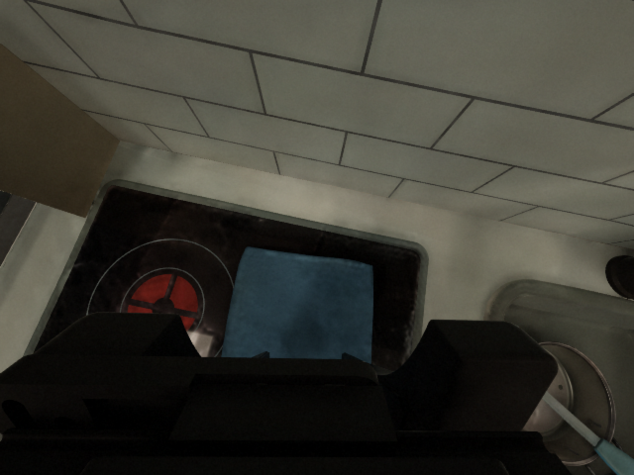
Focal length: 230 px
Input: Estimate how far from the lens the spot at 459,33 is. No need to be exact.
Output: 8 cm
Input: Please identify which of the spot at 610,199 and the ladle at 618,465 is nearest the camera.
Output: the spot at 610,199
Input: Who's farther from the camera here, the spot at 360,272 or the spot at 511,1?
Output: the spot at 360,272
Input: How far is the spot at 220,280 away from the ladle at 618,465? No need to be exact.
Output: 35 cm
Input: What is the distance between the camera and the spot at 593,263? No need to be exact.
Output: 20 cm
